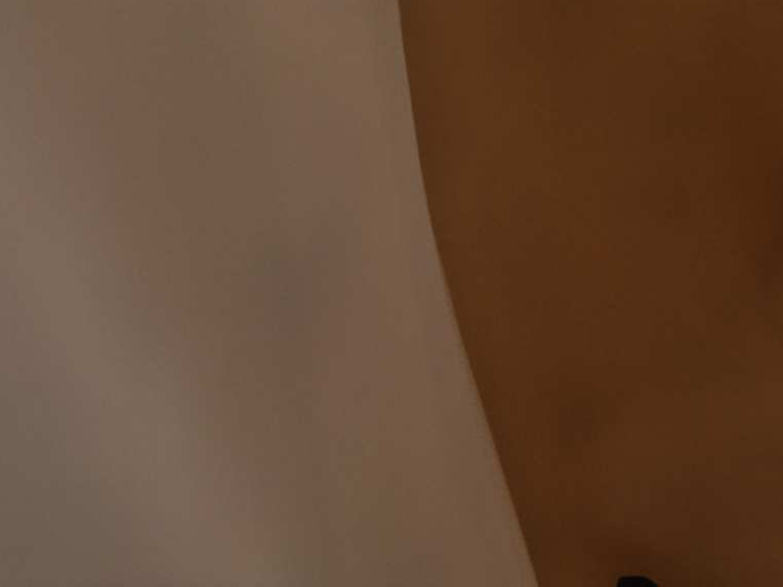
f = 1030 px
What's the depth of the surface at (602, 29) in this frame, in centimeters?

Roughly 11.5 centimetres

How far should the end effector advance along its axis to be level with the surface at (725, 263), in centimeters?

Roughly 2.3 centimetres

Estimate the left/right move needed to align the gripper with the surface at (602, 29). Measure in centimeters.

2.3 centimetres to the right

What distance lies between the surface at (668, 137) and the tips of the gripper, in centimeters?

Roughly 6.2 centimetres

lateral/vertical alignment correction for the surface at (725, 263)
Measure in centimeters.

3.8 centimetres to the right; 3.3 centimetres up

